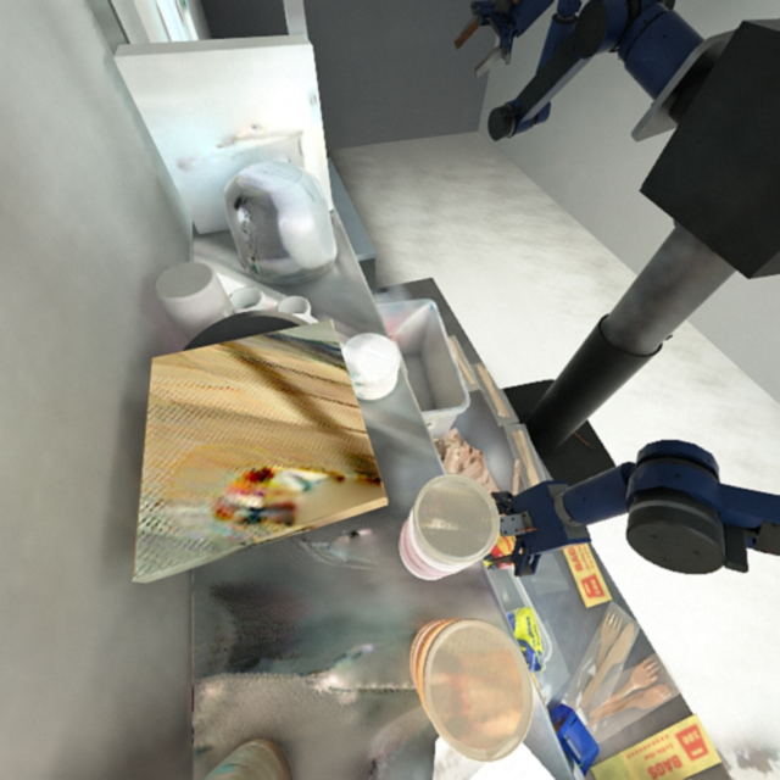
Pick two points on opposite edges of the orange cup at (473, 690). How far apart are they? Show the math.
True size: about 6.0 cm
Opposite edges: (423, 690), (532, 690)
Size in the image = 532 - 423 = 109 px
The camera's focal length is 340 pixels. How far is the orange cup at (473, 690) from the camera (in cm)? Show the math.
Depth = focal length * true size / size in the image = 340 * 6.0 / 109 = 18.7 cm
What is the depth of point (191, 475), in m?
0.26
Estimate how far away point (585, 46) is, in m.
0.69
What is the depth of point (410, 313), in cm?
80.2
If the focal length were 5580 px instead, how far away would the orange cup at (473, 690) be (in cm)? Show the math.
Depth = focal length * true size / size in the image = 5580 * 6.0 / 109 = 307.2 cm
